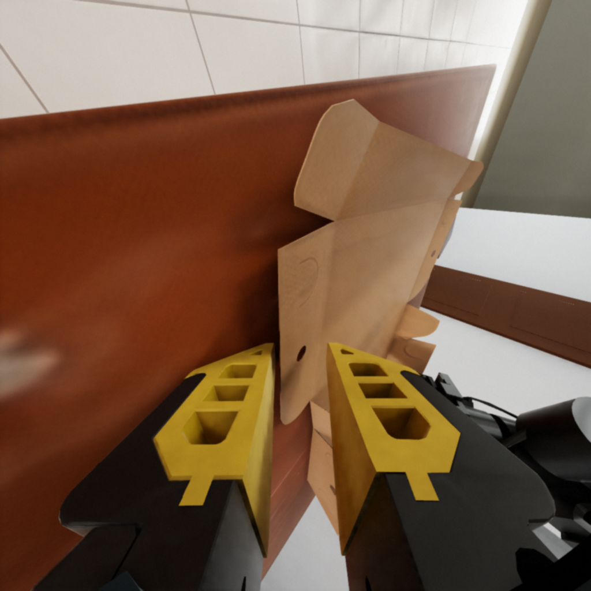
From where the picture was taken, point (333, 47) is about 32.7 inches away.
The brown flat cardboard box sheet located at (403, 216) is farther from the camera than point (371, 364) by 2.5 inches.
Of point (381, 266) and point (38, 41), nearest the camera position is point (381, 266).
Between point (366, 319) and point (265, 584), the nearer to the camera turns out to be point (366, 319).
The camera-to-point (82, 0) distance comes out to 16.0 inches.
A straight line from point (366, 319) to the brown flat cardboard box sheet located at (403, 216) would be 3.2 inches long.
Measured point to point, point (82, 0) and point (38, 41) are 4.9 inches apart.
